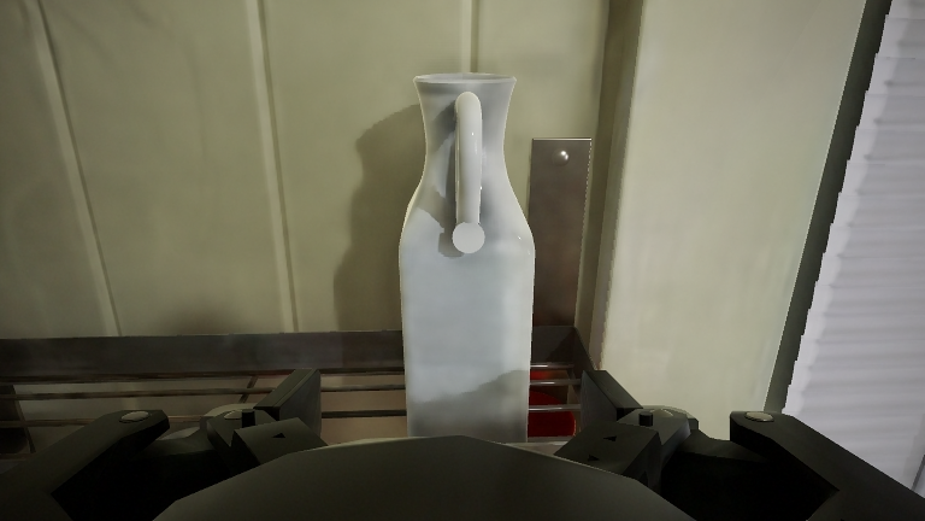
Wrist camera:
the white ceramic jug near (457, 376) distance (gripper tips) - 2.3 centimeters
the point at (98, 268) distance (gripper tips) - 18.6 centimeters
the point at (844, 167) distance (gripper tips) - 33.3 centimeters
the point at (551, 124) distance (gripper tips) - 12.5 centimeters
